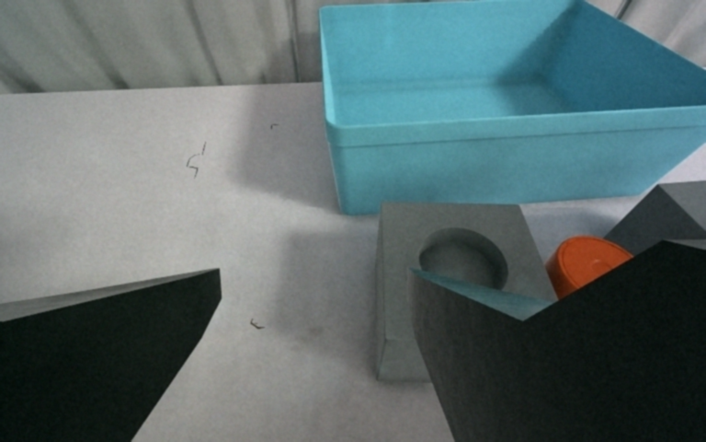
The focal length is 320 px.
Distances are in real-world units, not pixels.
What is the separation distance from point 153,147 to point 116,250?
0.492 feet

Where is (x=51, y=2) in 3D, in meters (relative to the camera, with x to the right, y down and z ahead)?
(-0.366, -0.265, 0.382)

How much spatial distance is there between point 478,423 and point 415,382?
17.2 centimetres

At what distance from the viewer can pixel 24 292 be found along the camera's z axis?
254 mm

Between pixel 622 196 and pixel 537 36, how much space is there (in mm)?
246

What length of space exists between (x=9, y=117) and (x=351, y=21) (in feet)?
1.531

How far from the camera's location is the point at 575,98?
0.398m

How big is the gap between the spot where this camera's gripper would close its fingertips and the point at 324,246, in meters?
0.182

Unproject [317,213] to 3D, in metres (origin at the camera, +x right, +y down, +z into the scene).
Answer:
(-0.034, -0.008, 0.307)

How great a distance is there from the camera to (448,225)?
194 millimetres

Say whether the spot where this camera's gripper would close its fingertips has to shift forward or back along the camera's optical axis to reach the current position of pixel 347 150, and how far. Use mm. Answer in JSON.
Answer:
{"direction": "forward", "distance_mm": 133}

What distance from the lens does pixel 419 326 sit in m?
0.084

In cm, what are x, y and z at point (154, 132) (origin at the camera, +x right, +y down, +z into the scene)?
(-24.8, -11.1, 39.4)

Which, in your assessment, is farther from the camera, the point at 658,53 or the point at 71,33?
the point at 71,33

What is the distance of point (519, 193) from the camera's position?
0.296 metres

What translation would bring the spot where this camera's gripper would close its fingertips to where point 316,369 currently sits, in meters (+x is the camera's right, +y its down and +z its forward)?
(-0.012, 0.080, 0.115)

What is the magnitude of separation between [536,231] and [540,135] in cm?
9.5

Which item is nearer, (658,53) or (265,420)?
(265,420)

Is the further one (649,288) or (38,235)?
(38,235)

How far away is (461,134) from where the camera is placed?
23.0 cm

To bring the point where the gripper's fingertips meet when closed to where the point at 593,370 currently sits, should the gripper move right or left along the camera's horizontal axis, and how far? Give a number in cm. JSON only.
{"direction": "right", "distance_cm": 3.7}

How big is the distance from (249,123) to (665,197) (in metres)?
0.408

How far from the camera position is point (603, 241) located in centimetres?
18.5

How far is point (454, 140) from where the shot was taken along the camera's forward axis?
0.234 m

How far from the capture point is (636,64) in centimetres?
32.3

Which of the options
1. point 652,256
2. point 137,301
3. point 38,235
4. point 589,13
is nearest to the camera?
point 652,256

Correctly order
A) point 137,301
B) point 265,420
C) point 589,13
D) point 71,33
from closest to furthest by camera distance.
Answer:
1. point 137,301
2. point 265,420
3. point 589,13
4. point 71,33
